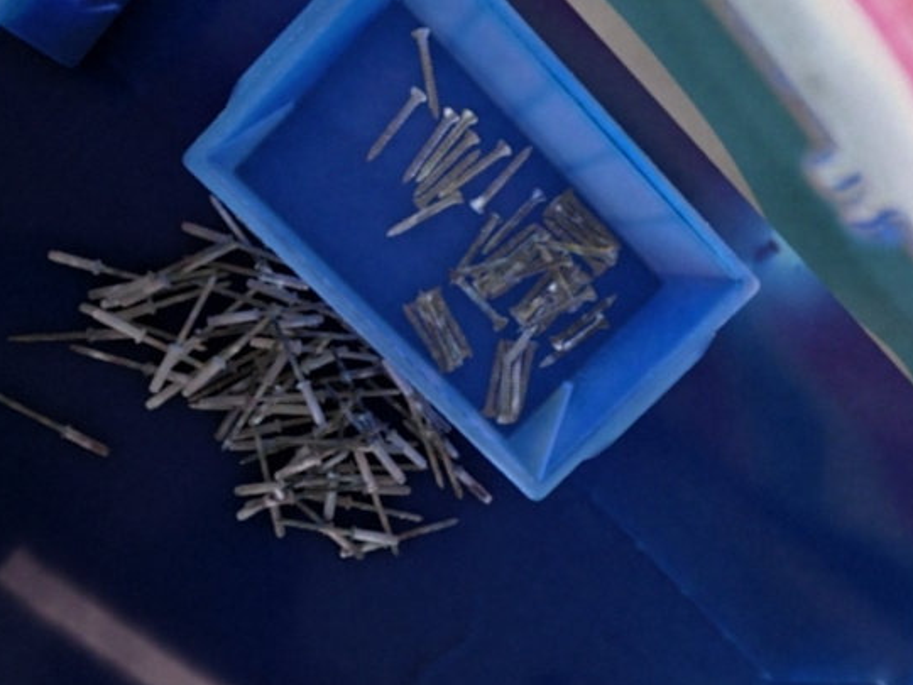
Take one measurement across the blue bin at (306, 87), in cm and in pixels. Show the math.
Actual span ≈ 15.0 cm
Opposite edges: (291, 24), (661, 394)
Span in the image = sqrt((661 - 291)^2 + (394 - 24)^2) = 523 px
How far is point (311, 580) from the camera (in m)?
0.248
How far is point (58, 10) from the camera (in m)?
0.190
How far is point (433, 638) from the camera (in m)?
0.254
